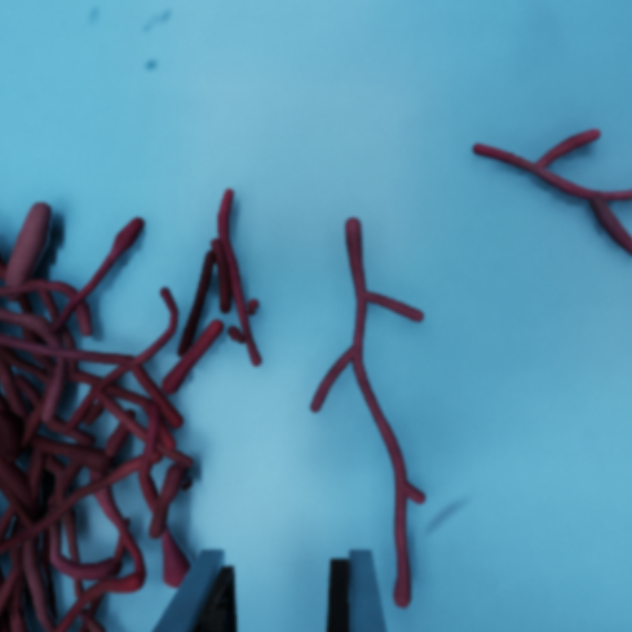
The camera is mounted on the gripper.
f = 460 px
Q1. How far is the dark red branched twig at <623, 237> from me, looking through this camera?
A1. approx. 110 mm

Q2. In this picture, how far from the camera is the spot at <293, 138>?
A2. approx. 119 mm

Q3. I want to know how far the spot at <27, 468> is from the camera.
A3. approx. 135 mm

Q4. If you stretched a string from the spot at <289, 627> straight to the dark red branched twig at <623, 237>, how long would it be?
A4. approx. 128 mm

